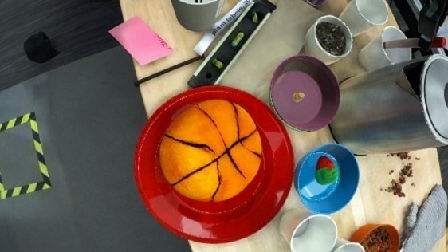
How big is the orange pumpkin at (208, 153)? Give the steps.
Real size ~ 14.2 cm
Edge pixels: (174, 188), (248, 114)
Apparent size = sqrt((248 - 174)**2 + (188 - 114)**2) = 105 px
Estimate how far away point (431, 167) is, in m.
0.441
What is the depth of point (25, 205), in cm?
128.4
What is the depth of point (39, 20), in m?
1.482
